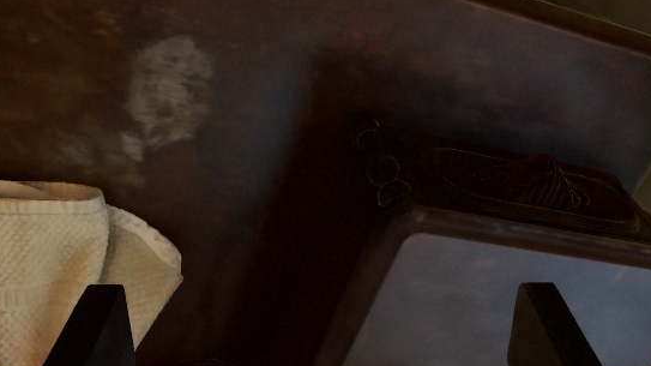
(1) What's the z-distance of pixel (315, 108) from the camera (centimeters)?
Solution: 44 centimeters
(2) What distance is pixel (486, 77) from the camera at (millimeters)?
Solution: 448 millimeters
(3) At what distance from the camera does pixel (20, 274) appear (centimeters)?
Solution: 42 centimeters
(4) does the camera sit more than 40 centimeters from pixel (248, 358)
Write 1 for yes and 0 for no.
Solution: 1
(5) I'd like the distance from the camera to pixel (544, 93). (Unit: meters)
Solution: 0.46 meters
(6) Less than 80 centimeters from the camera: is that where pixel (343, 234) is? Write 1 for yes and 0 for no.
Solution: 1
